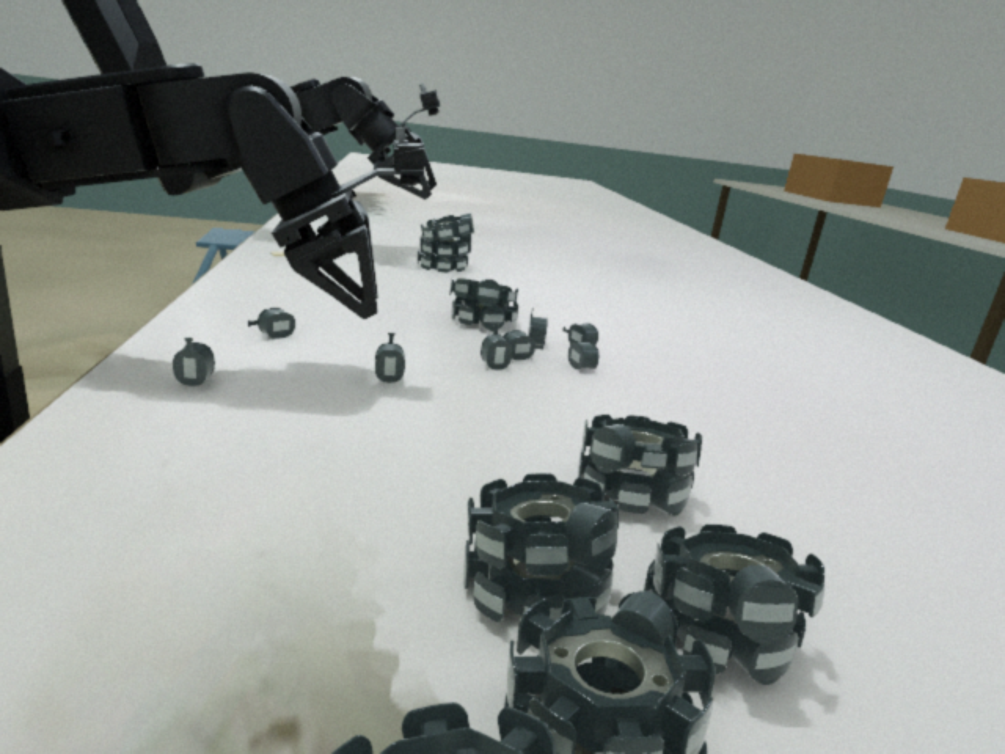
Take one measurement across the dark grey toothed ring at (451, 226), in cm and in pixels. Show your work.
True span: about 8.2 cm
Edges: (422, 232), (472, 222)
Apparent span = sqrt((472 - 422)^2 + (232 - 222)^2) = 51 px
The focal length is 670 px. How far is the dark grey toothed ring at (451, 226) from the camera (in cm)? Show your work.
Depth = focal length * true span / apparent span = 670 * 8.2 / 51 = 107.7 cm
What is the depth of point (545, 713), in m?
0.251
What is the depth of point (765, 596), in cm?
31.6
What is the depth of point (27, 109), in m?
0.512
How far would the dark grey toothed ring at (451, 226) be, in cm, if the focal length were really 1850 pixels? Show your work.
Depth = focal length * true span / apparent span = 1850 * 8.2 / 51 = 297.5 cm
